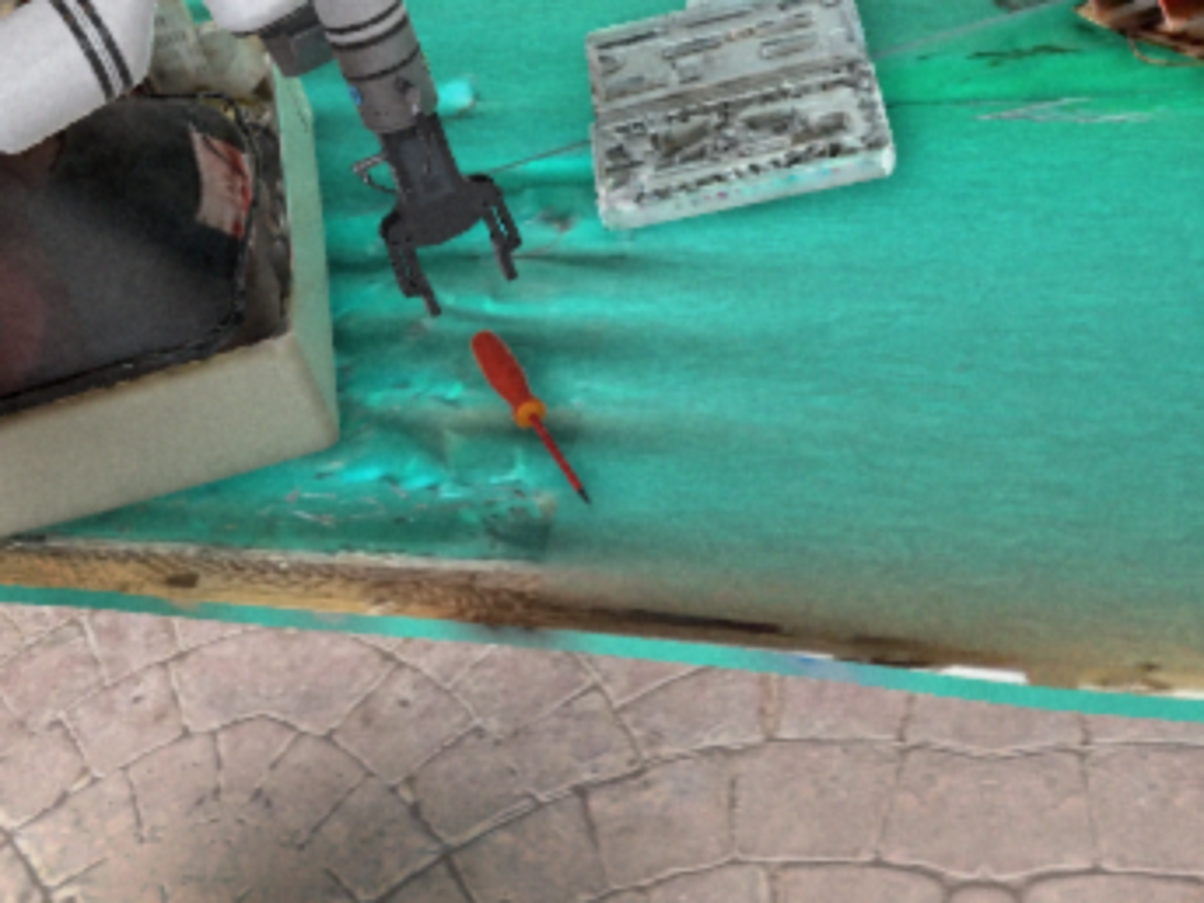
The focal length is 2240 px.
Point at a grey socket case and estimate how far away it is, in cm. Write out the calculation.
Position in the image: (698, 75)
Edges: (591, 126), (874, 68)
Size in the image = √((874 − 591)² + (126 − 68)²) = 289 px
Physical size ≈ 23.7 cm
Distance from the camera = focal length × physical size ÷ size in the image = 2240 × 23.7 ÷ 289 = 183.7 cm
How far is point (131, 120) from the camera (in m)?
1.81
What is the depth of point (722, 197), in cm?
178.1
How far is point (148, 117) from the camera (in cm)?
182.0
